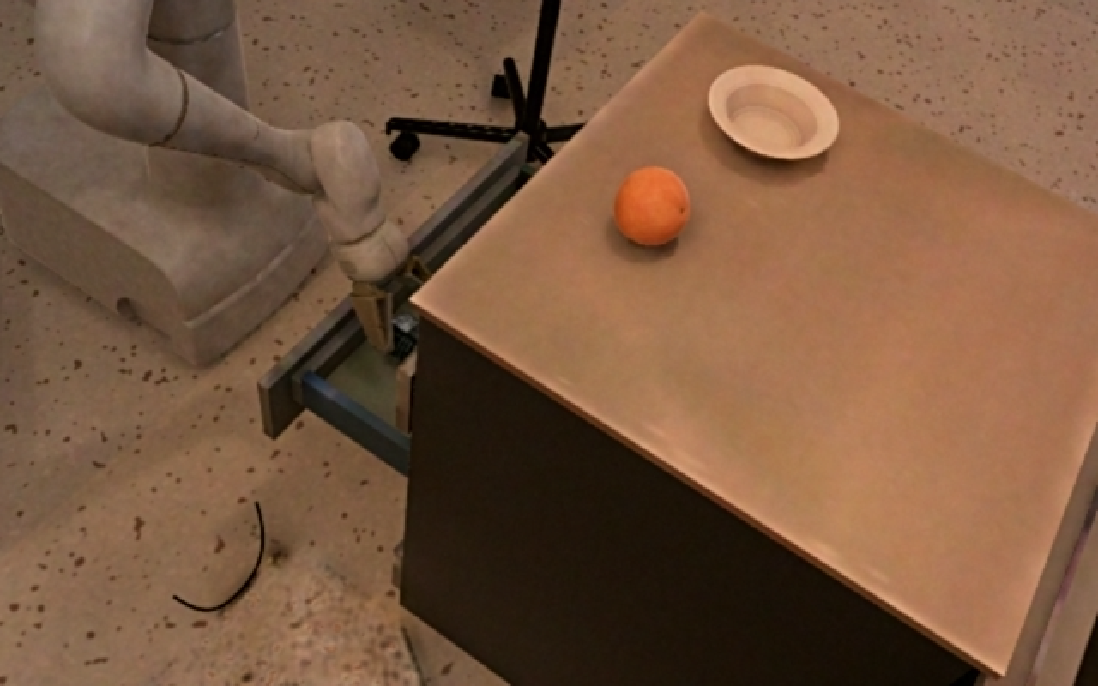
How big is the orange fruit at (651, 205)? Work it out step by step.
Actual span ≈ 8.0 cm
Edge pixels: (651, 166), (651, 245)
Span in the image = 245 − 166 = 79 px
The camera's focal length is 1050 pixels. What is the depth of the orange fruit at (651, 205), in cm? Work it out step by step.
Depth = focal length × actual span ÷ span in the image = 1050 × 8.0 ÷ 79 = 106.3 cm
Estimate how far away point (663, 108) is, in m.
1.24
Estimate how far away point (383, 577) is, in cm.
172.2
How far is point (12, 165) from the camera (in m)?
1.77
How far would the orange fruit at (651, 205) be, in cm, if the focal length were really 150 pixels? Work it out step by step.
Depth = focal length × actual span ÷ span in the image = 150 × 8.0 ÷ 79 = 15.2 cm
